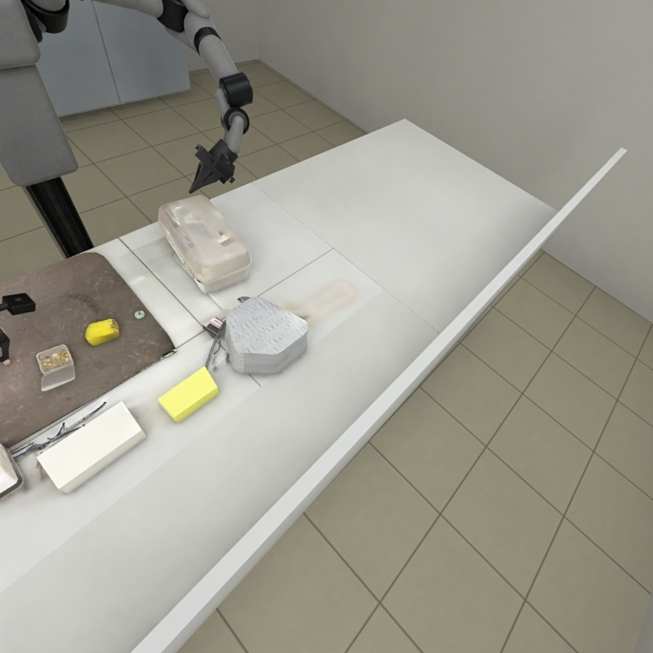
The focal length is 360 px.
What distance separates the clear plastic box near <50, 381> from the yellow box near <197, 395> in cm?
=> 30.7 cm
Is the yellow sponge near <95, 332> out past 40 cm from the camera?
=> yes
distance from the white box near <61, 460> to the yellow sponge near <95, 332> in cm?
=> 29.9 cm
